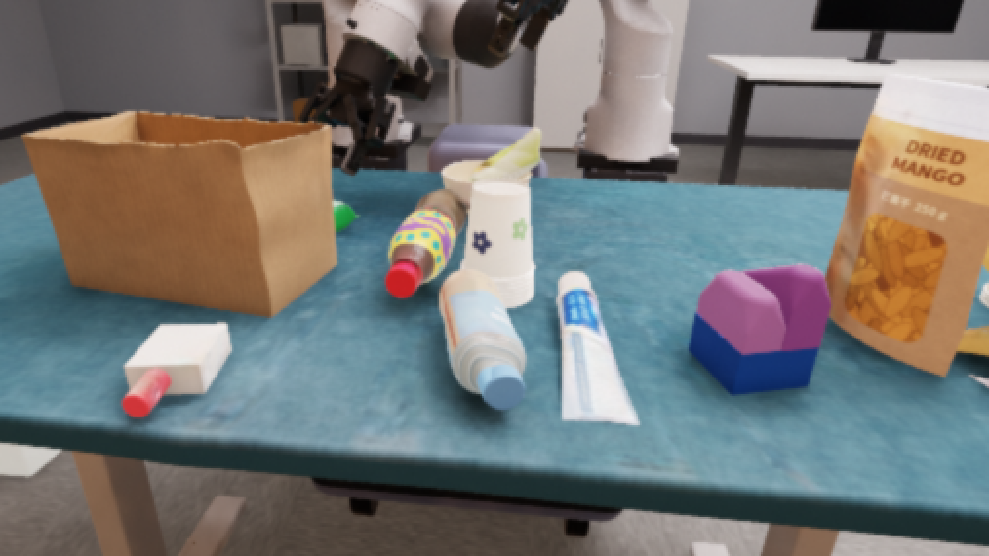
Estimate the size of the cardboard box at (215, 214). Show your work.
Real size: about 27.6 cm
Edges: (47, 205), (333, 221)
Size in the image = sqrt((333 - 47)^2 + (221 - 205)^2) = 286 px
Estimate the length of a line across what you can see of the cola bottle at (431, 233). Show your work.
Real size: about 5.7 cm
Edges: (405, 219), (453, 245)
Size in the image = sqrt((453 - 405)^2 + (245 - 219)^2) = 55 px
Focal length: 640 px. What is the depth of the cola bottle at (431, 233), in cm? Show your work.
Depth = focal length * real size / size in the image = 640 * 5.7 / 55 = 66.3 cm
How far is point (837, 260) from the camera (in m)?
0.603
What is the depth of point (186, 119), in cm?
70.2
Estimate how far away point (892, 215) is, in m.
0.532
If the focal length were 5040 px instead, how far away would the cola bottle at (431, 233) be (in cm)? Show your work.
Depth = focal length * real size / size in the image = 5040 * 5.7 / 55 = 522.3 cm
